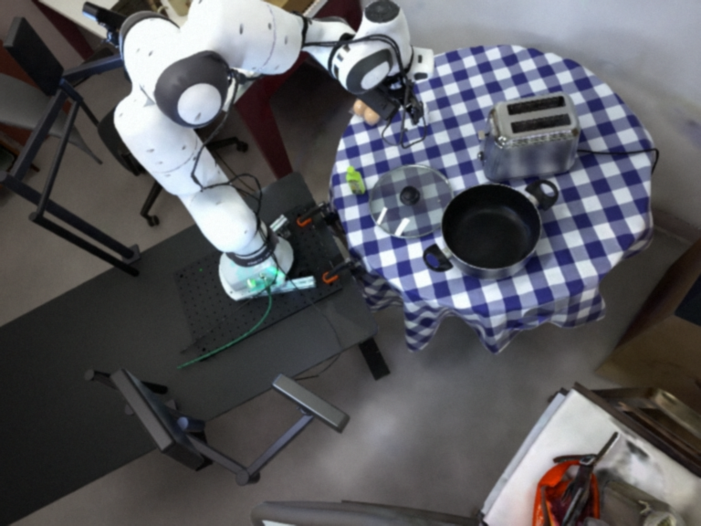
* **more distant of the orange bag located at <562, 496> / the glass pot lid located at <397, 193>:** the glass pot lid
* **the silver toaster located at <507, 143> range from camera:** 1.1 m
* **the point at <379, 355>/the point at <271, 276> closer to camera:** the point at <271, 276>
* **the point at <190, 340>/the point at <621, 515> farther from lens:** the point at <190, 340>
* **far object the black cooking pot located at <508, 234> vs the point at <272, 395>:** the point at <272, 395>
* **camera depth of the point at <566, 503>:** 1.1 m
